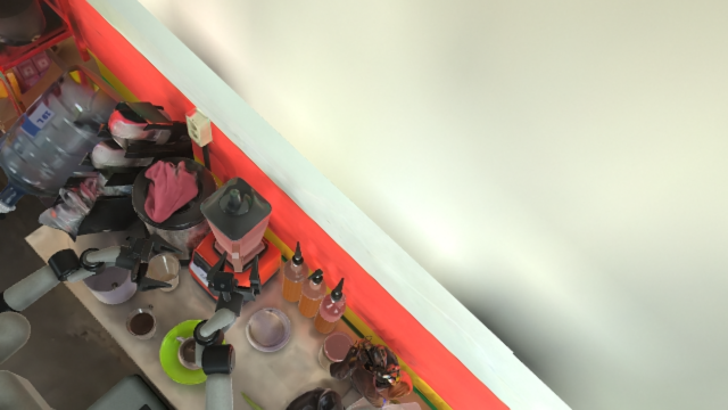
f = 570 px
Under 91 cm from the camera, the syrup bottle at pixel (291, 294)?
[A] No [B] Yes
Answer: A
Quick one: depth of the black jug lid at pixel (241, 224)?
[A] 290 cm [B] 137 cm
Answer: B
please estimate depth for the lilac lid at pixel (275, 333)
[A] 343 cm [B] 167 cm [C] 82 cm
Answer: B
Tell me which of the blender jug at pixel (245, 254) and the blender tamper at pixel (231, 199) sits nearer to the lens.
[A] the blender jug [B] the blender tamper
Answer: B
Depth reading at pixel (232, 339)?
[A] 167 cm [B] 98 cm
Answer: A
